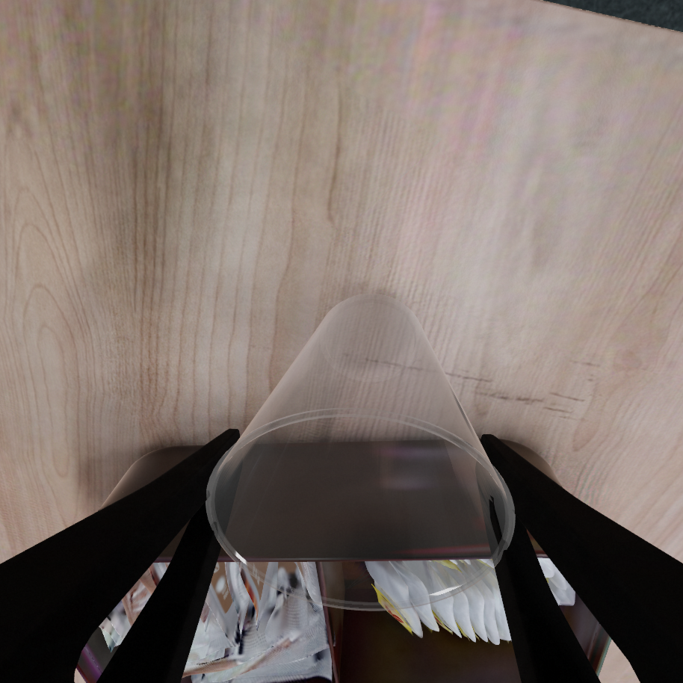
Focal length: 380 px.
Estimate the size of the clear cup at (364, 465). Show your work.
Actual span ≈ 7.1 cm
Opposite edges: (219, 543), (465, 412)
Span in pixels = √((465 - 219)² + (543 - 412)²) = 279 px
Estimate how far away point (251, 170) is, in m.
0.154
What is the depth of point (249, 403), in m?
0.201
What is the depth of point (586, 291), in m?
0.170
